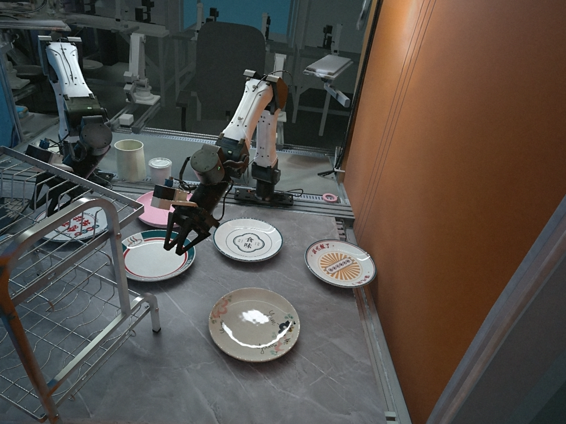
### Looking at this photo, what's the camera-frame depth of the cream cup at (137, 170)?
Estimated at 124.2 cm.

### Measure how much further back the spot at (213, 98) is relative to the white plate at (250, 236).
147.3 cm more distance.

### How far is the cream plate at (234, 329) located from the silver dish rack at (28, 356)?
About 40.6 cm apart.

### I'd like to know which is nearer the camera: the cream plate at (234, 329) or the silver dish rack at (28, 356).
Should be the silver dish rack.

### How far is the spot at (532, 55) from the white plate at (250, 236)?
It comes to 78.2 cm.

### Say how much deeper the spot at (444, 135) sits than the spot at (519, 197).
I'd say 20.8 cm.

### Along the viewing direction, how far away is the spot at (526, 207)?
The camera is 46.2 cm from the spot at (526, 207).

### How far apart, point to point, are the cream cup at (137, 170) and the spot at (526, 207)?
112.8 cm or so.

